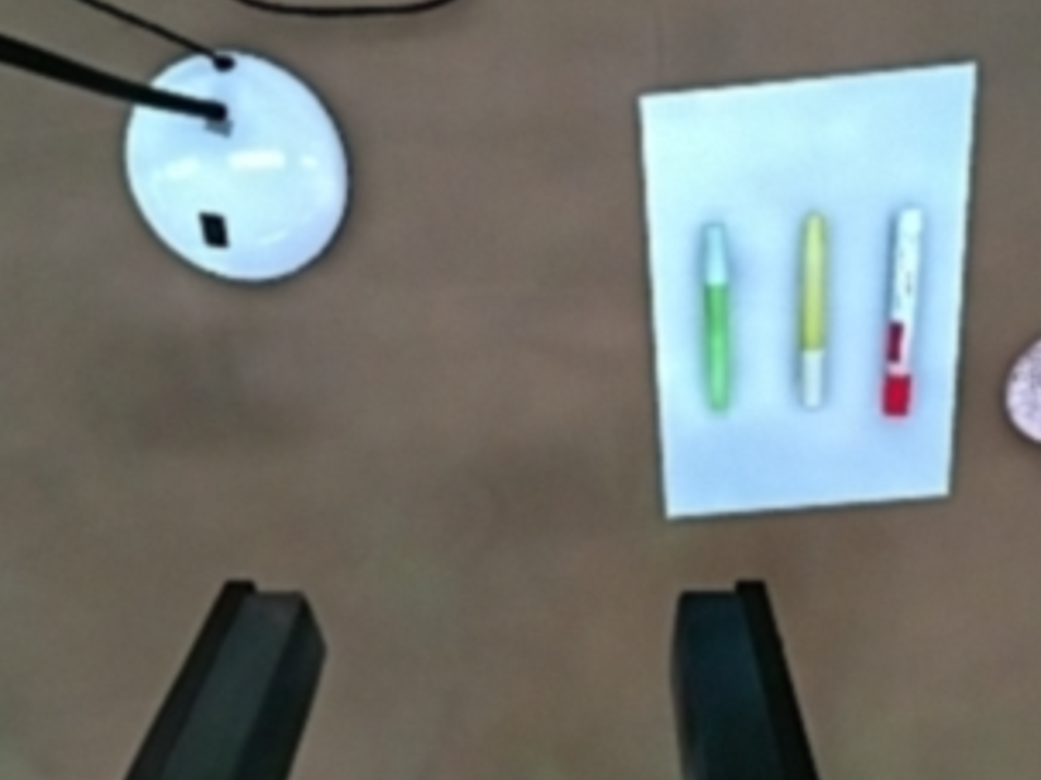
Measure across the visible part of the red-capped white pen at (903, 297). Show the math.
Physical size ~ 10.9 cm
Opposite edges: (898, 374), (910, 209)
Apparent size = sqrt((910 - 898)**2 + (374 - 209)**2) = 165 px
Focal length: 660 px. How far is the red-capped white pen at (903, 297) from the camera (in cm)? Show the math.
Depth = focal length * physical size / apparent size = 660 * 10.9 / 165 = 43.6 cm
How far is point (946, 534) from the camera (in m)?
0.505
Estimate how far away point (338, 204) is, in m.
0.430
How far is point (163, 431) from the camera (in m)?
0.482
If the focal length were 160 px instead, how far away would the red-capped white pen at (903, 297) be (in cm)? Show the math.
Depth = focal length * physical size / apparent size = 160 * 10.9 / 165 = 10.6 cm
